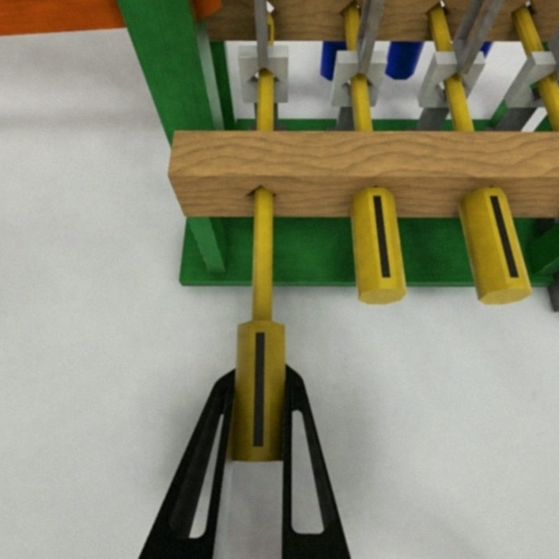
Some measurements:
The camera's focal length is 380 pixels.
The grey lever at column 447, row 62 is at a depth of 17.1 cm.
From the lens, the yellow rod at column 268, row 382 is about 11.6 cm away.
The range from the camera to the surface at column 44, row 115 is 28.9 cm.
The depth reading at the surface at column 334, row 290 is 22.9 cm.
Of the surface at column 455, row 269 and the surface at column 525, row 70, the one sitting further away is the surface at column 455, row 269.
